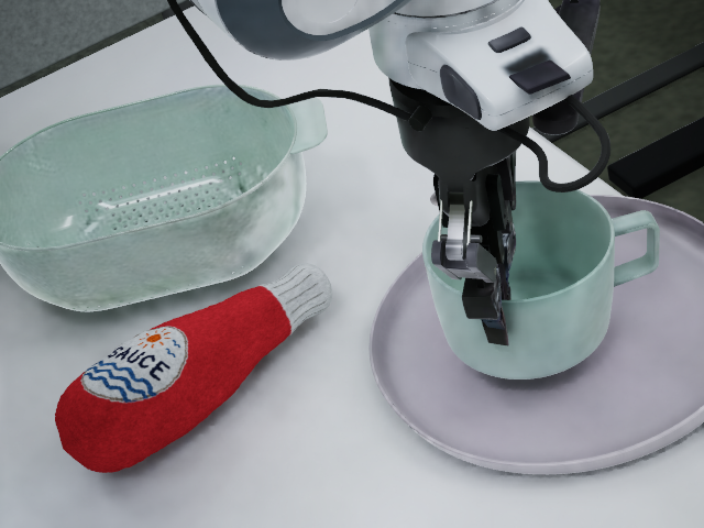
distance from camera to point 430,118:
809 millimetres.
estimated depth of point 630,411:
1003 millimetres.
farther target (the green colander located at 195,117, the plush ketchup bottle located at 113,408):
The green colander.
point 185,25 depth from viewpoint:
846 millimetres.
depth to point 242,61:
1458 millimetres.
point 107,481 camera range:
1067 millimetres.
